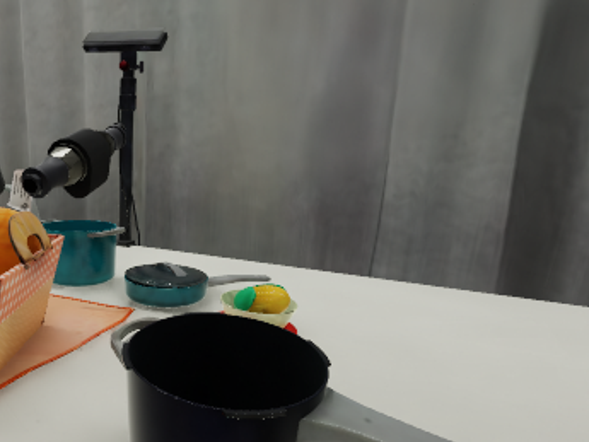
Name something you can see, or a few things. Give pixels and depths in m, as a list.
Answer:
- black pot [207, 376]: 0.314 m
- frying pan [197, 294]: 0.576 m

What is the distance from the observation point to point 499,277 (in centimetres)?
88.1

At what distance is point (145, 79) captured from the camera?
1.015 meters

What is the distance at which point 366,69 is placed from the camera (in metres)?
0.893

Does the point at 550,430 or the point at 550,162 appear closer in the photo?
the point at 550,430

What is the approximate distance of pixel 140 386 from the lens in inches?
8.47

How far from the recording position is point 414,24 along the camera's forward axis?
2.801 feet

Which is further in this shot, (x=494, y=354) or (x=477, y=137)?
(x=477, y=137)

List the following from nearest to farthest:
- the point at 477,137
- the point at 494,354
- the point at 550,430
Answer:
1. the point at 550,430
2. the point at 494,354
3. the point at 477,137

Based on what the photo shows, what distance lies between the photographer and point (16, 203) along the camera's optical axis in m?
0.431

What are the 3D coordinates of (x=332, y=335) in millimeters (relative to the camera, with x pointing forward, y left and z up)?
(537, -34, -131)

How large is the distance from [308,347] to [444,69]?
26.84 inches

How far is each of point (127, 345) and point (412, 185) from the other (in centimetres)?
71.0

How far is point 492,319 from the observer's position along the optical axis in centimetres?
65.7

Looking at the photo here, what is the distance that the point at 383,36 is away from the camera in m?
0.879

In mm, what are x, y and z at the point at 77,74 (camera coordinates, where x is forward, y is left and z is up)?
(1100, 542, 362)

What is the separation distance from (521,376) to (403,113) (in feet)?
1.637

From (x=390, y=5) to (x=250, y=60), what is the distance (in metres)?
0.239
